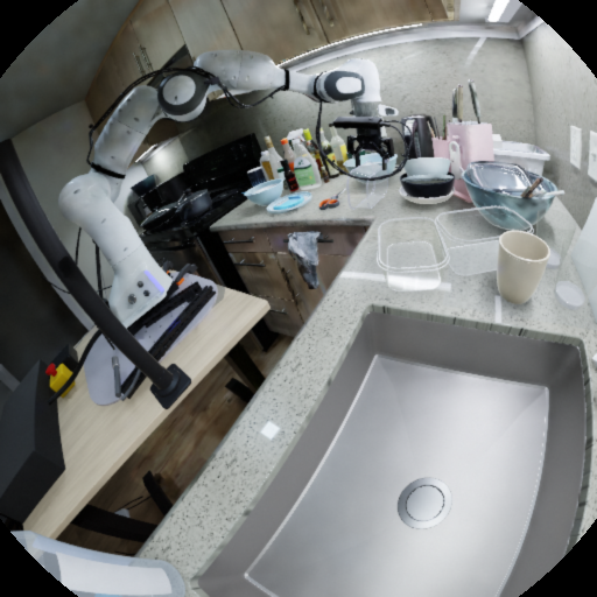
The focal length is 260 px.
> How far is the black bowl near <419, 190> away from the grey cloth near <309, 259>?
It's about 17.0 inches.
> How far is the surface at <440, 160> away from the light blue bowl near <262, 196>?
It's about 27.5 inches.
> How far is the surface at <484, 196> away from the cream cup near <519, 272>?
It's about 9.9 inches.
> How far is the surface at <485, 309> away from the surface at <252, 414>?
It's about 15.6 inches.
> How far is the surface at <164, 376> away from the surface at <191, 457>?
It's about 43.5 inches.
